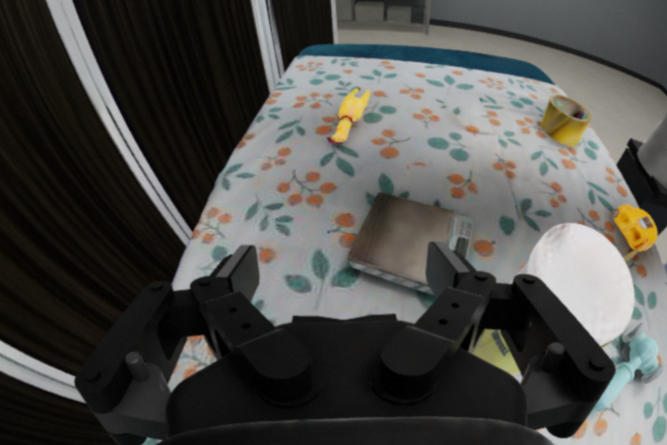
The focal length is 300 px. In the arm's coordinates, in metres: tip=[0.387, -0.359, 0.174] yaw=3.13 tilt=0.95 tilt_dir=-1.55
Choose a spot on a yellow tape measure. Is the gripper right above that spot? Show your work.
Yellow tape measure: at (633, 227)
Spot straight below the gripper: (351, 337)
Gap right in the picture ~ 0.417 m
Gap up in the picture ~ 0.074 m
Picture right, in the arm's axes = (cos(yaw), sin(yaw)) = (cos(3.13), sin(3.13)) = (-1.000, 0.012)
Picture up, in the arm's axes = (-sin(yaw), cos(yaw)) = (-0.012, -1.000)
Move = gap right * picture right + gap up * picture up = 0.417 * (-1.000, 0.012) + 0.074 * (-0.012, -1.000) = (-0.418, -0.069) m
New position = tip + move = (0.387, -0.359) + (-0.418, -0.069) = (-0.031, -0.428) m
Length of the move = sqrt((-0.418)**2 + (-0.069)**2) = 0.424 m
Lined up (within 0.02 m)? 0.424 >= 0.02, so no
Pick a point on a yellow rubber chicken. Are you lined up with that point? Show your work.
Yellow rubber chicken: at (357, 106)
Spot straight below the gripper: (351, 337)
Gap right in the picture ~ 0.024 m
Gap up in the picture ~ 0.356 m
Picture right, in the arm's axes = (cos(yaw), sin(yaw)) = (cos(3.13), sin(3.13)) = (-1.000, 0.012)
Picture up, in the arm's axes = (-sin(yaw), cos(yaw)) = (-0.012, -1.000)
Move = gap right * picture right + gap up * picture up = 0.024 * (-1.000, 0.012) + 0.356 * (-0.012, -1.000) = (-0.028, -0.356) m
New position = tip + move = (0.387, -0.359) + (-0.028, -0.356) = (0.359, -0.715) m
Length of the move = sqrt((-0.028)**2 + (-0.356)**2) = 0.357 m
Lined up (within 0.02 m)? 0.357 >= 0.02, so no
